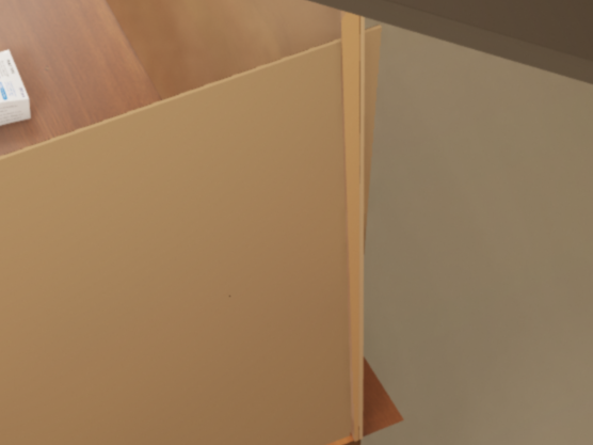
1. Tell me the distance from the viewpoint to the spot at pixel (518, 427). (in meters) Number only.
5.17
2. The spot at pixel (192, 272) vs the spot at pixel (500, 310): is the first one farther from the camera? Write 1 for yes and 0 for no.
0
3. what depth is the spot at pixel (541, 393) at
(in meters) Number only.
5.20
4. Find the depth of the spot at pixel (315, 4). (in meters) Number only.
3.79
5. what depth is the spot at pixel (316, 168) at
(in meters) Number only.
3.84
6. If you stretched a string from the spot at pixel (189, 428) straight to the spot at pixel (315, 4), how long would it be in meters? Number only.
0.54
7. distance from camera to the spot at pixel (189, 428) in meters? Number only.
4.10
